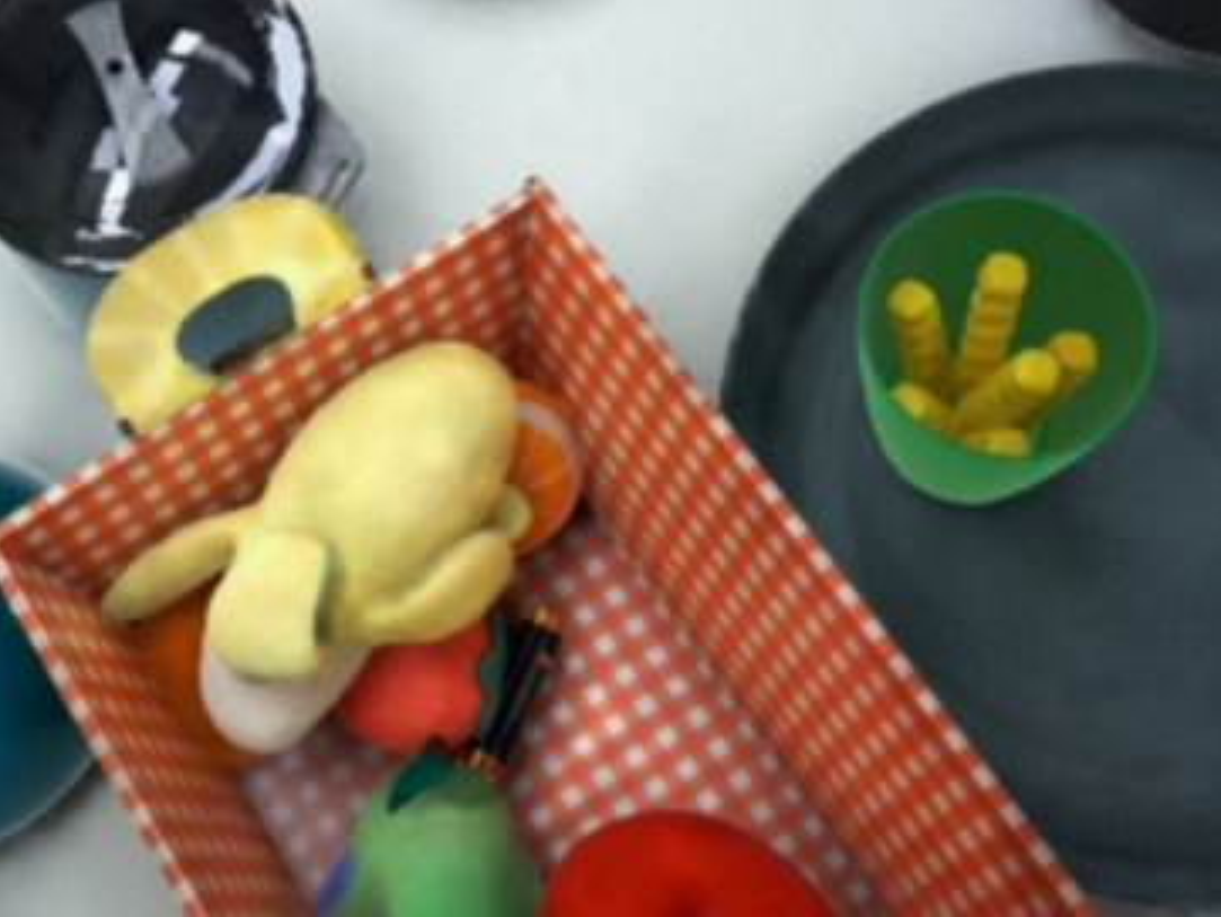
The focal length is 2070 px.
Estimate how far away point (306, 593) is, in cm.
52.0
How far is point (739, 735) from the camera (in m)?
0.59
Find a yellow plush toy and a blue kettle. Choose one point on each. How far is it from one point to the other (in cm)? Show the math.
Yellow plush toy: at (306, 576), depth ≈ 52.3 cm
Blue kettle: at (8, 695), depth ≈ 56.6 cm
Difference across the image ≈ 9.3 cm
Depth difference = 56.6 − 52.3 = 4.3 cm
Straight-line distance = √(difference across the image² + depth difference²) = √(9.3² + 4.3²) = 10.2 cm
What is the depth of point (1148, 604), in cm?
59.8
